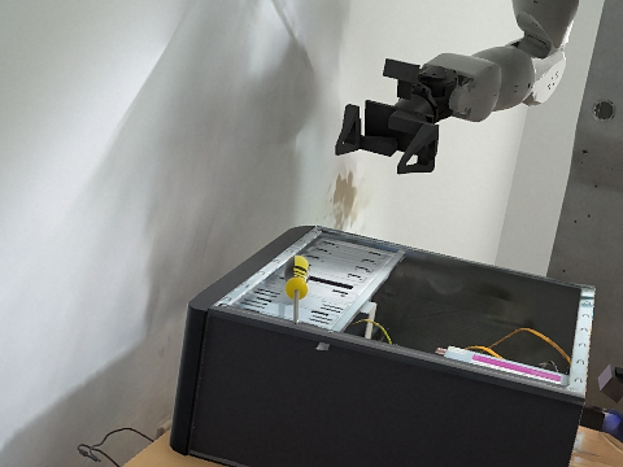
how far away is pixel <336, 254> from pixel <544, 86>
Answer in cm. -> 69 centimetres.
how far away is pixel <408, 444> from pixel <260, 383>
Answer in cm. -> 16 centimetres.
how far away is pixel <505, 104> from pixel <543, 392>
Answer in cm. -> 82 centimetres.
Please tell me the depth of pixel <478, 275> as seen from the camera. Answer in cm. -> 142 centimetres.
